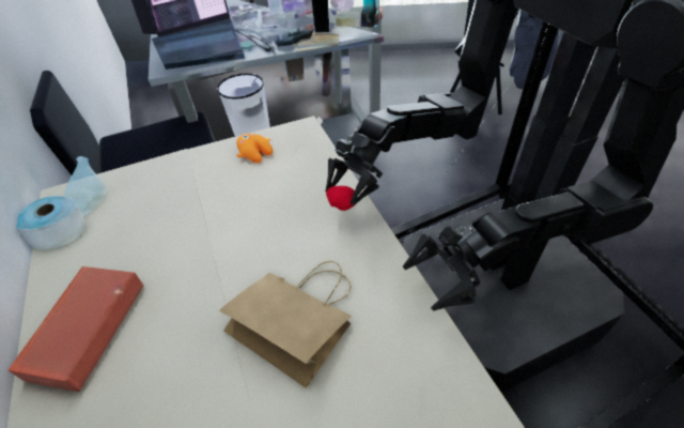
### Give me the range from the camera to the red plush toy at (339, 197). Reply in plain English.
The estimated depth of the red plush toy at (339, 197) from the camera is 91.4 cm.

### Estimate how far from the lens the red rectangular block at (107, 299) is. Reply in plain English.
Measured from the camera, the red rectangular block at (107, 299) is 82.3 cm away.

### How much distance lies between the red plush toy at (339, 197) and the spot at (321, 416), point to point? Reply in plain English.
The distance separating the red plush toy at (339, 197) and the spot at (321, 416) is roughly 43.7 cm.

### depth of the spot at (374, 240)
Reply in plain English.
The spot at (374, 240) is at a depth of 95.4 cm.

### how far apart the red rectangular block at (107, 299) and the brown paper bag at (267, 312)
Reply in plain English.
The distance separating the red rectangular block at (107, 299) and the brown paper bag at (267, 312) is roughly 33.2 cm.

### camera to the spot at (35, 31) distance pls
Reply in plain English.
Measured from the camera, the spot at (35, 31) is 153.3 cm away.

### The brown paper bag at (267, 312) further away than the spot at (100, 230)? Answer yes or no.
no

